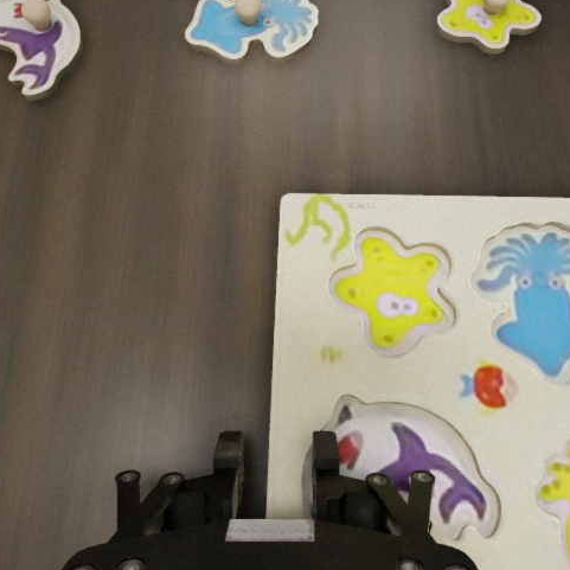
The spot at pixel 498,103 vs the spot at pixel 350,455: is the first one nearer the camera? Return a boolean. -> False
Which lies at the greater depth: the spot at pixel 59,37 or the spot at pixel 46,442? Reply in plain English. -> The spot at pixel 59,37 lies farther out.
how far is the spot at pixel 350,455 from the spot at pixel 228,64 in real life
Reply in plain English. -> About 18.5 cm.
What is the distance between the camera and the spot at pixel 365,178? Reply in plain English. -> Estimated at 23.2 cm.
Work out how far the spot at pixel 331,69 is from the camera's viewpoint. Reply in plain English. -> Roughly 25.4 cm.
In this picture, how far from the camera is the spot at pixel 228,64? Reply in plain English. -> It's roughly 25.6 cm from the lens.
